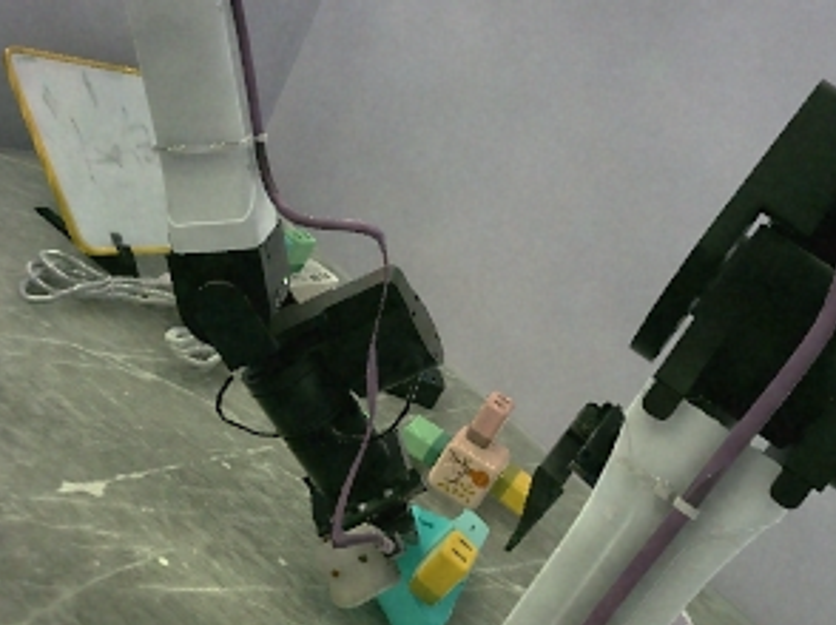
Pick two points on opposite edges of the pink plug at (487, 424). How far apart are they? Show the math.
True span ≈ 5.8 cm
Edge pixels: (475, 445), (505, 395)
Apparent span = sqrt((505 - 475)^2 + (445 - 395)^2) = 58 px
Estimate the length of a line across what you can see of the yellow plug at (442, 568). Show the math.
True span ≈ 5.6 cm
Edge pixels: (415, 596), (468, 542)
Apparent span = sqrt((468 - 415)^2 + (596 - 542)^2) = 76 px
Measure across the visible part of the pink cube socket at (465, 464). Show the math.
True span ≈ 5.6 cm
Edge pixels: (443, 450), (492, 482)
Apparent span = sqrt((492 - 443)^2 + (482 - 450)^2) = 59 px
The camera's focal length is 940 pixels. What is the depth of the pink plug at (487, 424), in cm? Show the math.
Depth = focal length * true span / apparent span = 940 * 5.8 / 58 = 94.0 cm
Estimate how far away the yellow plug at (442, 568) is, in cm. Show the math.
Depth = focal length * true span / apparent span = 940 * 5.6 / 76 = 69.3 cm
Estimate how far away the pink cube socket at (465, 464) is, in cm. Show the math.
Depth = focal length * true span / apparent span = 940 * 5.6 / 59 = 89.2 cm
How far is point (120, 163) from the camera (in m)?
0.975
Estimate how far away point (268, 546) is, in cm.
72.5
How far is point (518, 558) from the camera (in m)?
0.906
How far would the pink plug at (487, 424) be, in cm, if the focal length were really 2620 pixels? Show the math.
Depth = focal length * true span / apparent span = 2620 * 5.8 / 58 = 262.0 cm
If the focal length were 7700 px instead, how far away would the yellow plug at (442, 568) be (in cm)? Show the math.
Depth = focal length * true span / apparent span = 7700 * 5.6 / 76 = 567.4 cm
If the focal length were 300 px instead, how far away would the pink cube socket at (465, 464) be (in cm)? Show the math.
Depth = focal length * true span / apparent span = 300 * 5.6 / 59 = 28.5 cm
